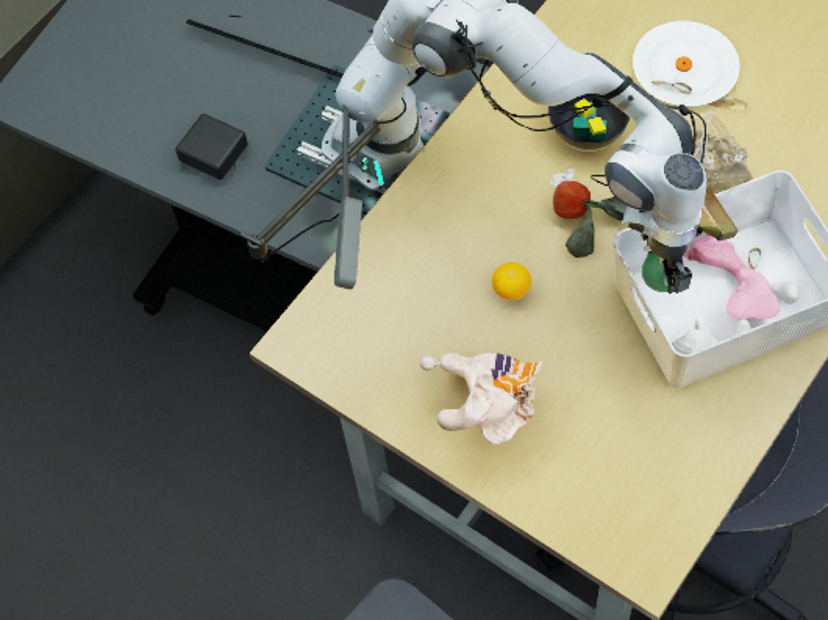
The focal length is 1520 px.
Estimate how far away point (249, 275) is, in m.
3.96
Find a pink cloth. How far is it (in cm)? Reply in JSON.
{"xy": [752, 305], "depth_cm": 288.8}
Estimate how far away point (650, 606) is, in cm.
268.6
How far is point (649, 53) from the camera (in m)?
3.25
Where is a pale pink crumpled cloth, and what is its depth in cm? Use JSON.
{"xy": [491, 381], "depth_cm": 280.5}
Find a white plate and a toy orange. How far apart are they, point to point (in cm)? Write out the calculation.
White plate: pixel (663, 42), depth ≈ 327.0 cm
Toy orange: pixel (517, 286), depth ≈ 294.1 cm
Gap in the image plane ≈ 62.0 cm
Depth gap = 327.0 - 294.1 = 32.9 cm
Distance = √(gap in the image plane² + depth gap²) = √(62.0² + 32.9²) = 70.2 cm
